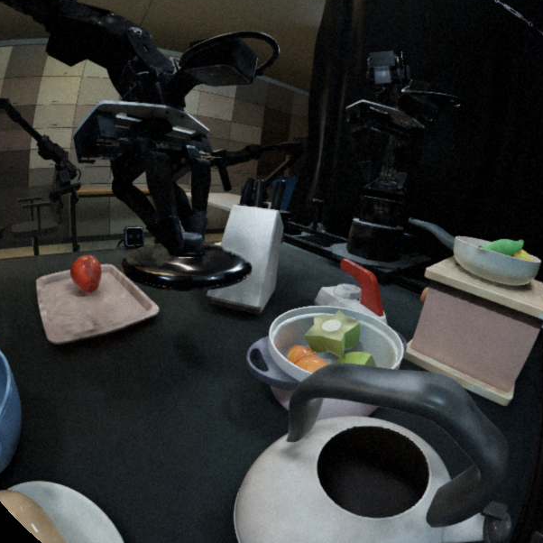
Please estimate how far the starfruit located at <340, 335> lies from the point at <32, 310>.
about 15.2 inches
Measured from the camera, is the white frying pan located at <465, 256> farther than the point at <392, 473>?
yes
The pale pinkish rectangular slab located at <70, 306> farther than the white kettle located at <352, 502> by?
about 6.9 inches
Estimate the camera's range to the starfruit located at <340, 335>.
about 8.8 inches
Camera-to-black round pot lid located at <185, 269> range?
about 7.4 inches
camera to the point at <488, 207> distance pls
about 18.2 inches
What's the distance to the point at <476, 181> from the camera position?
about 19.0 inches
